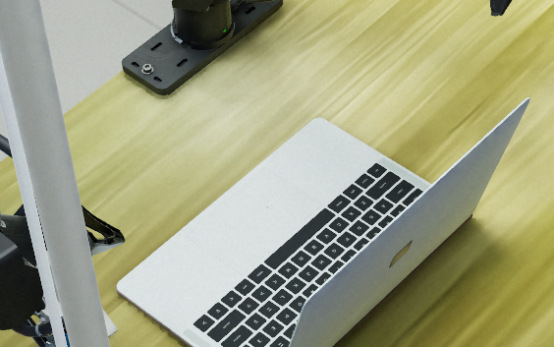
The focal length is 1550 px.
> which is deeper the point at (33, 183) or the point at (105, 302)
the point at (105, 302)
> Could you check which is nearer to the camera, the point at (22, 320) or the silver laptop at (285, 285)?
the point at (22, 320)
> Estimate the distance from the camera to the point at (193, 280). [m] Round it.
~1.5 m
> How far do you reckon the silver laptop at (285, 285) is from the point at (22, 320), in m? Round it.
~0.4 m
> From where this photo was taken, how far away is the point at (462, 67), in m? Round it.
~1.7 m
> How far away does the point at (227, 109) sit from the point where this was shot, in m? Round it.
~1.7 m
